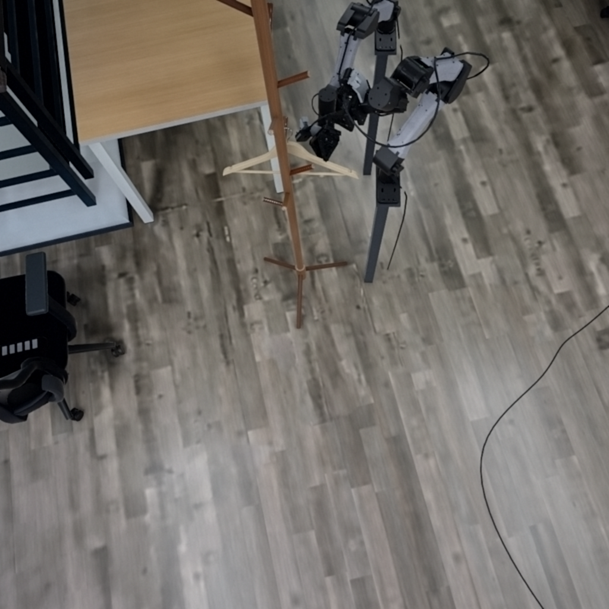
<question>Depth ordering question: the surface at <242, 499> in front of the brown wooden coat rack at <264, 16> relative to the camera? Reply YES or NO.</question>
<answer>NO</answer>
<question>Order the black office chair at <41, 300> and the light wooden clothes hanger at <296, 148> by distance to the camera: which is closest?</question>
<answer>light wooden clothes hanger</answer>
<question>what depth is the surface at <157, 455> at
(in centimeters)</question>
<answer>242</answer>
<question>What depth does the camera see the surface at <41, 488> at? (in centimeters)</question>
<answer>240</answer>
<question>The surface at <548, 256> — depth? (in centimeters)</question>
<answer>264</answer>
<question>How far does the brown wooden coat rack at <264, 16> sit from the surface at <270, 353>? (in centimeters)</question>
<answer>169</answer>
